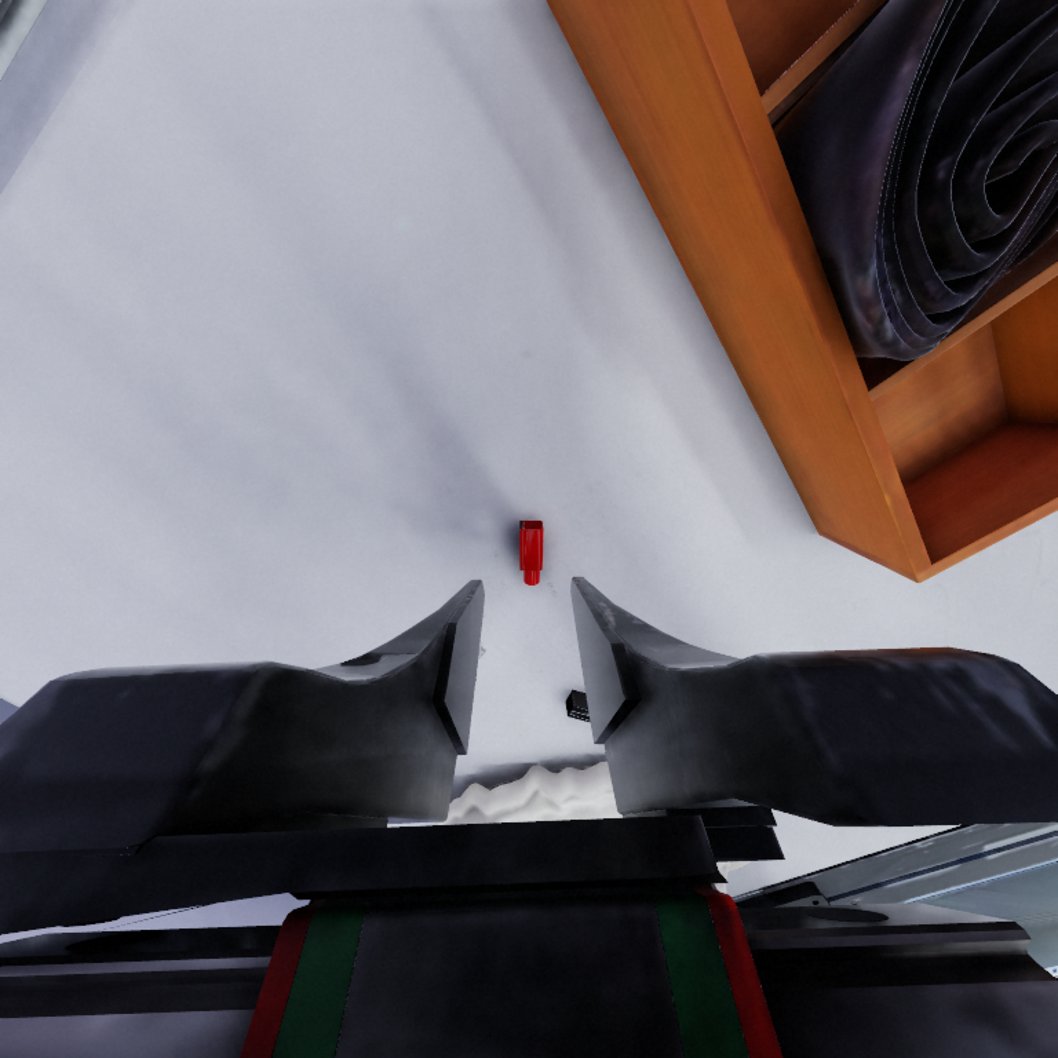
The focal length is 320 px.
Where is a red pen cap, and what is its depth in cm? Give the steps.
Position in the image: (532, 536)
Edge pixels: (531, 520), (531, 585)
Size in the image = 585 - 520 = 65 px
Actual size ≈ 3.5 cm
Distance from the camera = focal length × actual size / size in the image = 320 × 3.5 / 65 = 17.2 cm
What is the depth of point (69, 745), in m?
0.026
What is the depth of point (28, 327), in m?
0.131
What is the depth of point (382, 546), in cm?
17.4
